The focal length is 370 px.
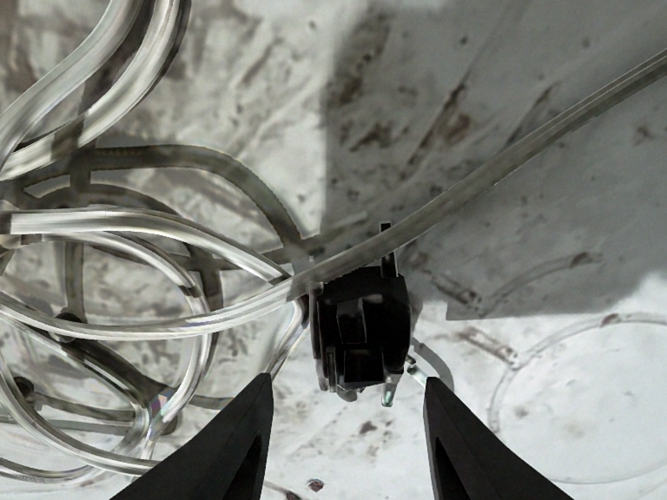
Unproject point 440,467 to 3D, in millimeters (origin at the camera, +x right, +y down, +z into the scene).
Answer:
(26, 52, 88)

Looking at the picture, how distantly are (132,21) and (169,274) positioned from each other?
65mm

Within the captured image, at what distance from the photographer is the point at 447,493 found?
85mm

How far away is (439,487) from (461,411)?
0.02 metres

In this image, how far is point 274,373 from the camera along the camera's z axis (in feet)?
0.43

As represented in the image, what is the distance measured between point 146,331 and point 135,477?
74 millimetres

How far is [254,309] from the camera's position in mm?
105

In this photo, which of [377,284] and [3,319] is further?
[3,319]

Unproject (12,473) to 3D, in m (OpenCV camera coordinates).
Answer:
(-0.118, 0.082, 0.136)

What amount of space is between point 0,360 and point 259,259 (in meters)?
0.08

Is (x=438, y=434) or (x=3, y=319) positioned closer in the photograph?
(x=438, y=434)

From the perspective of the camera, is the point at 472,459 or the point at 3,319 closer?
the point at 472,459

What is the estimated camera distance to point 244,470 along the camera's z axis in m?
0.09

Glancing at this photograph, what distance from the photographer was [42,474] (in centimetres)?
13.7

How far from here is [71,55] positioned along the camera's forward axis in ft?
0.27

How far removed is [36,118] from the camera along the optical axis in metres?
0.08

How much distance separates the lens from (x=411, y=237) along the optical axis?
9.9 cm
